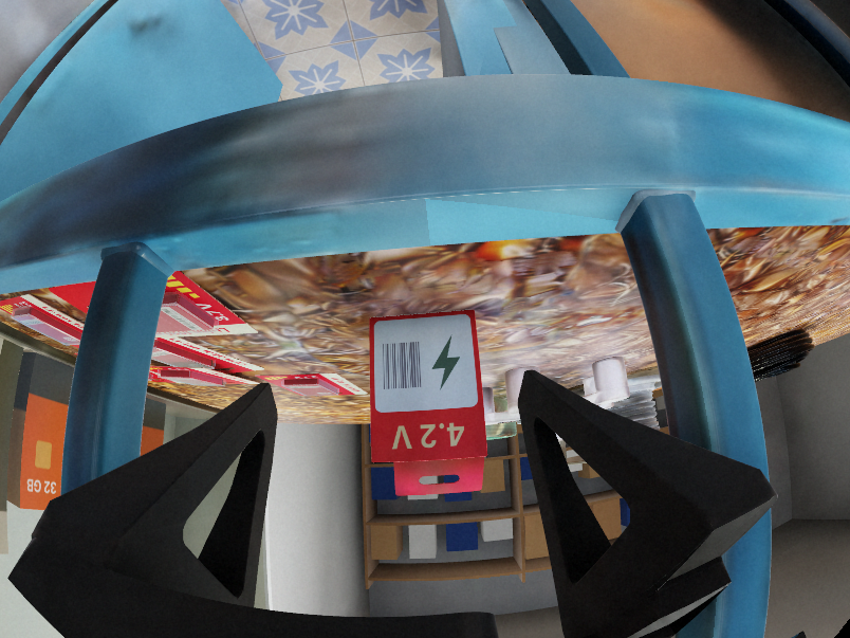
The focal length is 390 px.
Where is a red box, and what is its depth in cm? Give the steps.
Position in the image: (450, 433)
Edges: (370, 407), (483, 399)
Apparent span = sqrt((483 - 370)**2 + (407 - 399)**2) = 113 px
Physical span ~ 5.5 cm
Distance from the camera = focal length * physical span / apparent span = 390 * 5.5 / 113 = 19.0 cm
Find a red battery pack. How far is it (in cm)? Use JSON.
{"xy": [167, 372], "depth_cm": 28.0}
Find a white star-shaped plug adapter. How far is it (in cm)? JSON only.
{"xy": [599, 394], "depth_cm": 32.7}
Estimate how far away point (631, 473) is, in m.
0.055
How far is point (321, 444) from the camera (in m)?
1.855
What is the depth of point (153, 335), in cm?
12.4
